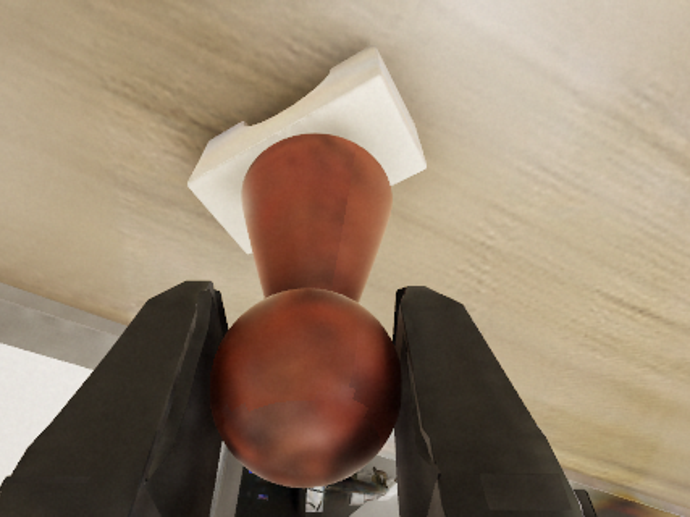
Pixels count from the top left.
Judging by eye, the point at x=563, y=33 is 0.137 m from the camera.
The real-world distance between the point at x=563, y=33 and the point at x=648, y=428 is approximately 0.228 m.
As the crow flies, the point at x=676, y=218 to the point at x=42, y=317 is 0.261 m.
Of the point at x=676, y=218 and the point at x=42, y=317, the more remote from the camera is the point at x=42, y=317.
The point at x=648, y=428 sits 0.262 m from the camera.
Of the point at x=445, y=130 and the point at x=366, y=427, nearest the camera position is the point at x=366, y=427.
